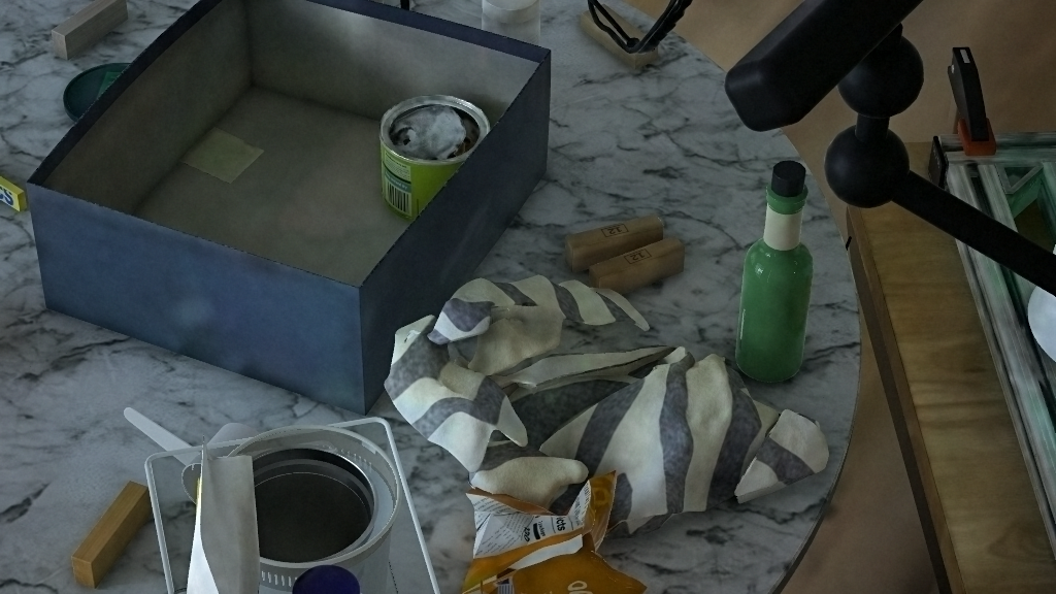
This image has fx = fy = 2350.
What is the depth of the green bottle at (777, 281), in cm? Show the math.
True size ~ 4.7 cm
Opposite edges: (742, 278), (811, 285)
Size in pixels = sqrt((811 - 742)**2 + (285 - 278)**2) = 69 px
Depth = focal length * true size / size in pixels = 2350 * 4.7 / 69 = 160.1 cm
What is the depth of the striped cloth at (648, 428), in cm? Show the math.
True size ~ 28.5 cm
Opposite edges: (396, 334), (793, 482)
Size in pixels = sqrt((793 - 396)**2 + (482 - 334)**2) = 424 px
Depth = focal length * true size / size in pixels = 2350 * 28.5 / 424 = 158.0 cm
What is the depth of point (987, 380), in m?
1.716
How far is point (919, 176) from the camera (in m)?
1.034
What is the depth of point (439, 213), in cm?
165.3
